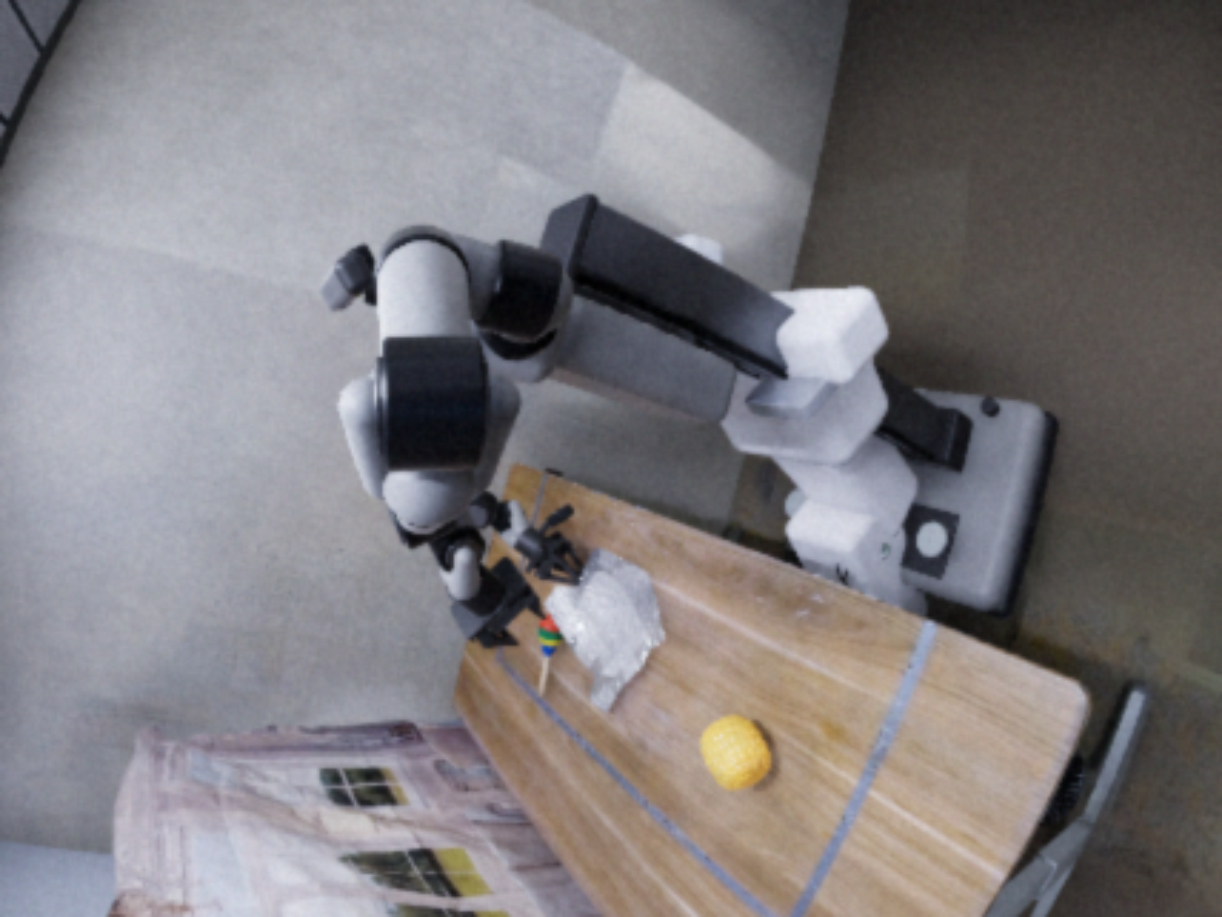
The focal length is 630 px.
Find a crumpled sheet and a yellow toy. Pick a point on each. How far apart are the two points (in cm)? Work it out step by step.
Crumpled sheet: pixel (592, 609), depth ≈ 124.0 cm
Yellow toy: pixel (732, 769), depth ≈ 78.0 cm
Offset across the image ≈ 24.3 cm
Depth offset = 124.0 − 78.0 = 46.0 cm
Straight-line distance = √(offset across the image² + depth offset²) = √(24.3² + 46.0²) = 52.0 cm
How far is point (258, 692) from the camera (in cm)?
151.4
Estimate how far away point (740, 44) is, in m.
1.706
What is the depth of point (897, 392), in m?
1.101
